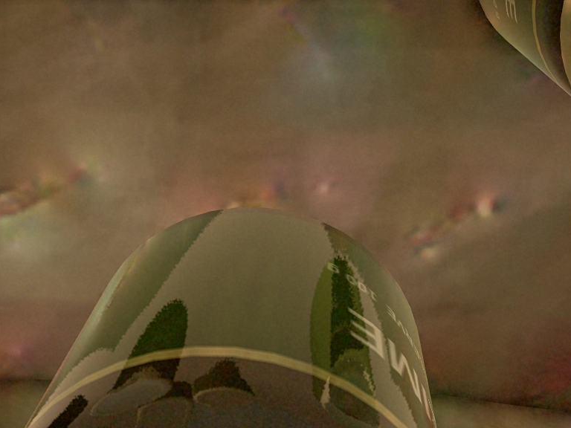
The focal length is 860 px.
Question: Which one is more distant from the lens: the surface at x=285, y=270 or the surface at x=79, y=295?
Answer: the surface at x=79, y=295

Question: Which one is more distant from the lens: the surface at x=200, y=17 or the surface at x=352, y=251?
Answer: the surface at x=200, y=17

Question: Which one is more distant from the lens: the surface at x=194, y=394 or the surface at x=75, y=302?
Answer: the surface at x=75, y=302

